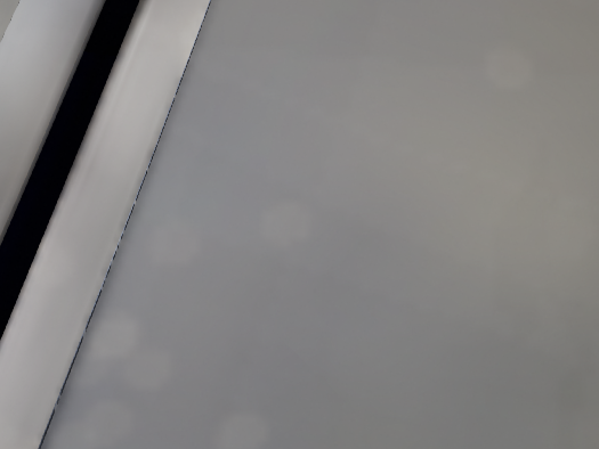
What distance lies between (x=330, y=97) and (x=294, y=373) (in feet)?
0.824

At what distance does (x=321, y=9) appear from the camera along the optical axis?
1435 mm

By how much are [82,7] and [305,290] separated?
0.328 meters

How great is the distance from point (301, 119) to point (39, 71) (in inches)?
8.08

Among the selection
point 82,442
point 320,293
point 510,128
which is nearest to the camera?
point 82,442

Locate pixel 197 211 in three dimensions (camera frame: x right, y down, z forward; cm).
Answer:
(-7.2, -0.9, 130.6)

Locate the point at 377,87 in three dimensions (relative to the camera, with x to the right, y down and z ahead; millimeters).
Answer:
(58, -103, 1382)

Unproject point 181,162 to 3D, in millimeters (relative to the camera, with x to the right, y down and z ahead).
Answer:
(-85, -45, 1336)

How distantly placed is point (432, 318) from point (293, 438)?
0.438ft

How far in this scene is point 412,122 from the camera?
1359 millimetres

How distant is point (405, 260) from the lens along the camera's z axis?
1277 millimetres

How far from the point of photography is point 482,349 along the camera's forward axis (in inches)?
48.38

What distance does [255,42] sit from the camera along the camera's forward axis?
141.3cm

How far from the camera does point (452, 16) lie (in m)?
1.429

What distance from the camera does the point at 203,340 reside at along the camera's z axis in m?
1.234

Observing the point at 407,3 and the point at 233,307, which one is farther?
the point at 407,3

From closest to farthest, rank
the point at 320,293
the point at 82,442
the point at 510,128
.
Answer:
the point at 82,442 → the point at 320,293 → the point at 510,128

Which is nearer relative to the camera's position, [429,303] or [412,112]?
[429,303]

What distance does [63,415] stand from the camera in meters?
1.196

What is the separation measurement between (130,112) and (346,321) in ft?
0.813

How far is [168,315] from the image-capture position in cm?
124.8

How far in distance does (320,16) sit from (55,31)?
0.672 ft

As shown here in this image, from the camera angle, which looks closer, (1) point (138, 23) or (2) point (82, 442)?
(2) point (82, 442)
